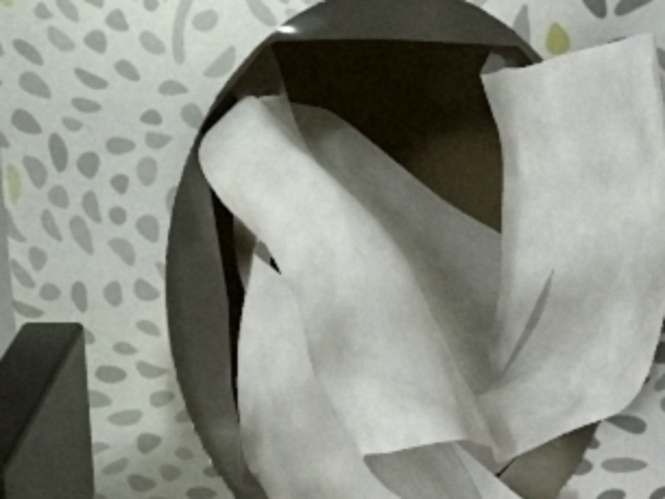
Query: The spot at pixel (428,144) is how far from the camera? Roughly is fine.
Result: About 34 centimeters.
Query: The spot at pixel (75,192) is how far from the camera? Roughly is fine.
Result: About 21 centimeters.
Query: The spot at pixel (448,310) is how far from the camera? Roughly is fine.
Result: About 23 centimeters.
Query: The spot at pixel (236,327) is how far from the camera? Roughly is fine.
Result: About 34 centimeters.
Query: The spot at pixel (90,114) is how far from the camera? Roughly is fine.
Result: About 21 centimeters.
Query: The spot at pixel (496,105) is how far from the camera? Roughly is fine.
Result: About 22 centimeters.
